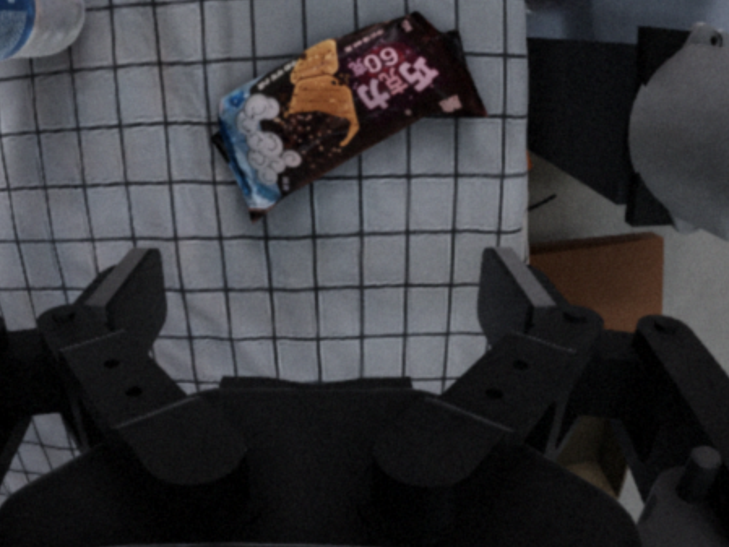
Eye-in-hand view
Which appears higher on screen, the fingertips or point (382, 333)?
The fingertips.
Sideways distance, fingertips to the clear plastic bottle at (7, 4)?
Left by 18 cm.
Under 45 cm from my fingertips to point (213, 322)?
Yes.
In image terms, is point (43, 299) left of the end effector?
Yes.
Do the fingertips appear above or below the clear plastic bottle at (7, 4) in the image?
Below.
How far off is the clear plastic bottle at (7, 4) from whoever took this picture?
28 cm.
